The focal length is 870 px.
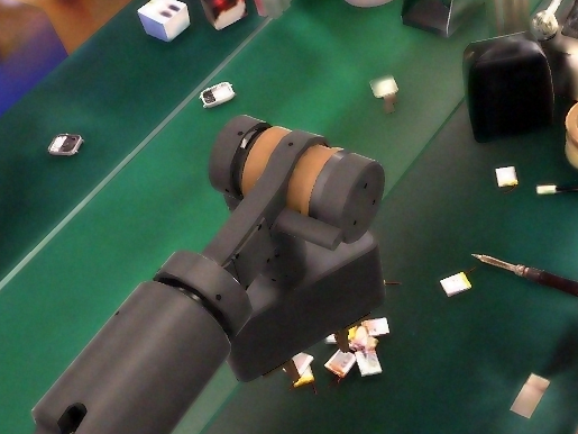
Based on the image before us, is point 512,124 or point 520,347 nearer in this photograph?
point 520,347

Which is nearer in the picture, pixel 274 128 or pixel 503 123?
pixel 274 128

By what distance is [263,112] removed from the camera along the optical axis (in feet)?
3.97

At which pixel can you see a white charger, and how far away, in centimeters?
(172,15), 135.1 centimeters

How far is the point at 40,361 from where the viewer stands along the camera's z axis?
3.312 ft

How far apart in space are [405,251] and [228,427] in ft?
0.92

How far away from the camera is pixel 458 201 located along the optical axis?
3.344ft

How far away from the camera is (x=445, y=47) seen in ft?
3.98

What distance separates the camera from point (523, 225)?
974mm

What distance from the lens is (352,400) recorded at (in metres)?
0.88

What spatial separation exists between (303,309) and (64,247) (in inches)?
21.97

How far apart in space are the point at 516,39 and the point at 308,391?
46.4 cm

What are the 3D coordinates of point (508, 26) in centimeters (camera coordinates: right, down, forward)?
(27.6, -23.8, 109.1)

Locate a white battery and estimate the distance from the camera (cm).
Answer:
[447,283], 94.0 cm

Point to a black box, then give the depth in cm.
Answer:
(501, 91), 101.2 cm

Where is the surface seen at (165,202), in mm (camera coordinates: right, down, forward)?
(-160, -18, 1136)

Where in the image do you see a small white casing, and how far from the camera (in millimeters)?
[218,95], 1253 millimeters

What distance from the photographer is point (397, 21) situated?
1.28m

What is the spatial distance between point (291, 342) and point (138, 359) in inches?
10.65

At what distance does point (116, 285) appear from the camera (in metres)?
1.06

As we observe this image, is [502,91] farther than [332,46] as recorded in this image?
No
